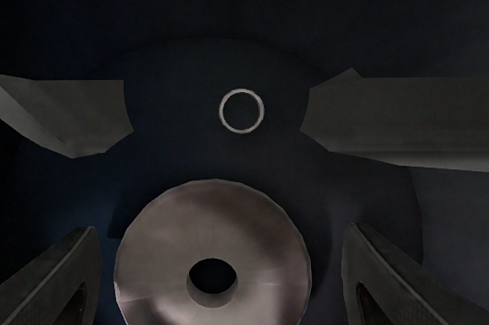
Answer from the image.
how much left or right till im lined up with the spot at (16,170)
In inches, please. 2.3 to the left
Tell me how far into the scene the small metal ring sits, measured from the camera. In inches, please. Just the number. 4.2
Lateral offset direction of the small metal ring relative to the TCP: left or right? right
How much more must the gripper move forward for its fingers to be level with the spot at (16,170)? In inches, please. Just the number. 0.6
